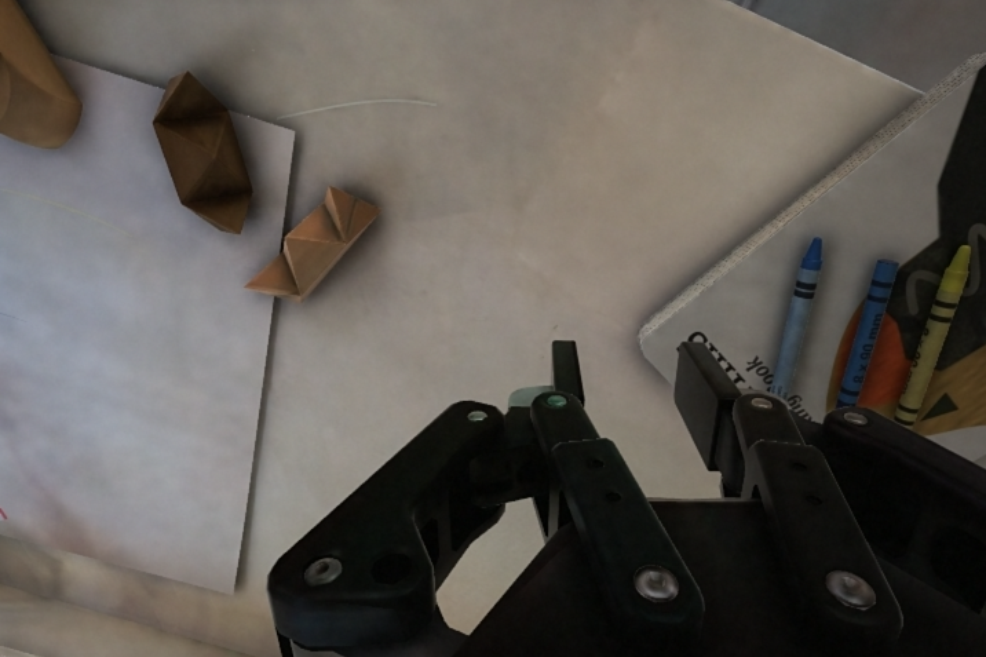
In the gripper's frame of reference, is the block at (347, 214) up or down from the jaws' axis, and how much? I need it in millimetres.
up 35 mm
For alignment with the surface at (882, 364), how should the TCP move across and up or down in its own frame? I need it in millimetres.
right 130 mm, down 32 mm
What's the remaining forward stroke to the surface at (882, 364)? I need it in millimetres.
70 mm
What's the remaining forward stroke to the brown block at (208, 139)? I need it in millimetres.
74 mm
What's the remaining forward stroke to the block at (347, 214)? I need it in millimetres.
74 mm
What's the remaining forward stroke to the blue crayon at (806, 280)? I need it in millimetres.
64 mm
